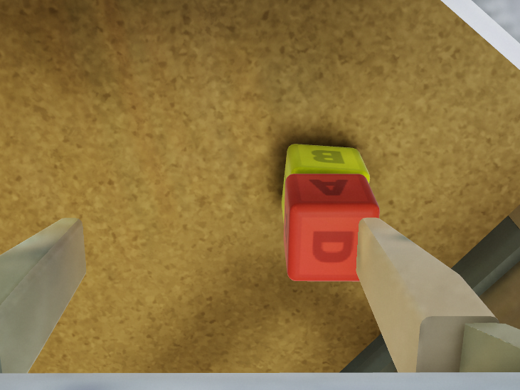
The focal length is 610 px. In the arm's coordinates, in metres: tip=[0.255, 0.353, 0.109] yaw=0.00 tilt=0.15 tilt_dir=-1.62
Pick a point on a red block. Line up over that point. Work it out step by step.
Red block: pixel (316, 203)
Going straight down, the gripper lands at: (231, 121)
Offset right in the picture ~ 0.033 m
Offset up in the picture ~ -0.011 m
Picture right, in the arm's axes = (cos(yaw), sin(yaw)) = (cos(0.00), sin(0.00)) = (1.000, 0.000)
Picture up, in the arm's axes = (-sin(yaw), cos(yaw)) = (0.000, 1.000)
Move = offset right * picture right + offset up * picture up = 0.033 * (1.000, 0.000) + (-0.011) * (0.000, 1.000) = (0.033, -0.011) m
New position = tip + move = (0.255, 0.353) + (0.033, -0.011) = (0.288, 0.342) m
Distance to move = sqrt(0.033**2 + (-0.011)**2) = 0.035 m
Lined up before the move (within 0.02 m)? 0.035 >= 0.02, so no
